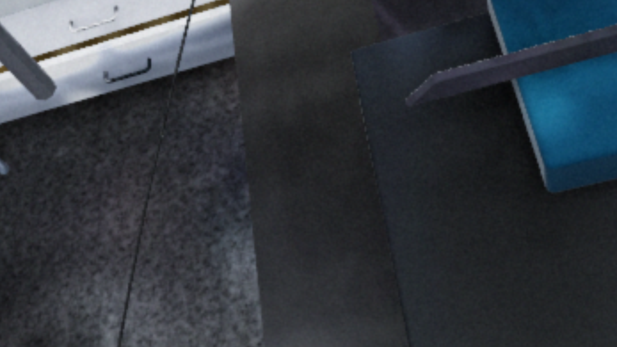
Let me know the depth of the spot at (260,93). Give it in millimetres. Answer: 852
Estimate how far from the lens the spot at (370,182) is. Give it in millimetres. Answer: 770
how far between the spot at (288,22) and the spot at (299,22)
Give it in millimetres. Answer: 13
Say the depth of the spot at (288,22). Give it in millimetres. Answer: 882
Which is farther from the spot the photo was taken from, the spot at (317,129) or the spot at (544,248)? Answer: spot at (317,129)
distance from camera to the spot at (299,22) (millimetres)? Answer: 878
camera to the spot at (9,54) distance pls
Give it in millimetres. Answer: 925
I'd like to know the distance between the spot at (260,93) and the spot at (544,248). Give it in millimetres. Answer: 373
